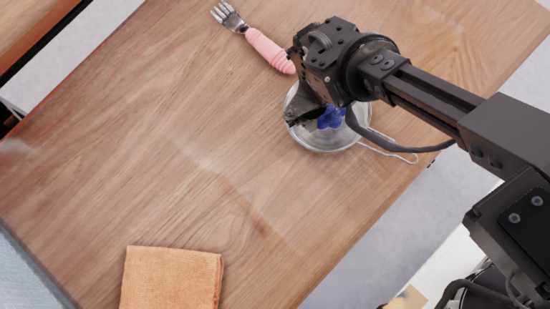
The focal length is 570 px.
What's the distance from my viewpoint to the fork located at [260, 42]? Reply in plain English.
The depth is 685 mm.
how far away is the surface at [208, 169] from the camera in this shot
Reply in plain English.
Depth: 668 mm.
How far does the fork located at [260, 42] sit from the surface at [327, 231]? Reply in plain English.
About 239 mm apart.
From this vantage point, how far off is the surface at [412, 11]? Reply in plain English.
Close to 697 mm.
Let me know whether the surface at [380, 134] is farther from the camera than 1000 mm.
no
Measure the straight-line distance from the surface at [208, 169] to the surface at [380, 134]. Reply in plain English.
Best guess: 204 mm.
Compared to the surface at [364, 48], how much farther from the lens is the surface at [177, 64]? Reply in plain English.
Around 313 mm deeper.
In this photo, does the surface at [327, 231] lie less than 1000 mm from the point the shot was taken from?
yes
